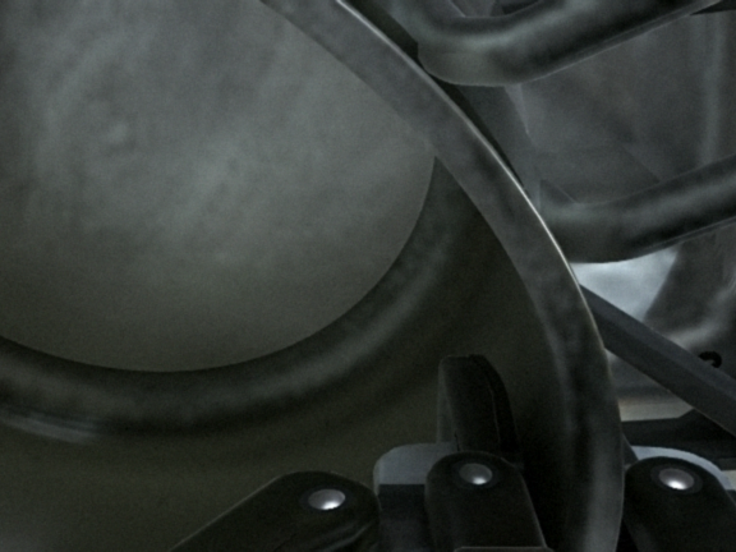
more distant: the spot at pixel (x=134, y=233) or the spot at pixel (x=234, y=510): The spot at pixel (x=134, y=233).
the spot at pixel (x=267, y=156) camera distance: 0.204 m.
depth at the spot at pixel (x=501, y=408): 0.144 m.
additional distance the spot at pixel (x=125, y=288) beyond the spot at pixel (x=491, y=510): 0.111 m.
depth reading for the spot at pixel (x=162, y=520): 0.224 m.
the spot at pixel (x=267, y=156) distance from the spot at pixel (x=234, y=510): 0.103 m.
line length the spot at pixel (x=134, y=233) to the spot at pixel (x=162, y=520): 0.063 m.
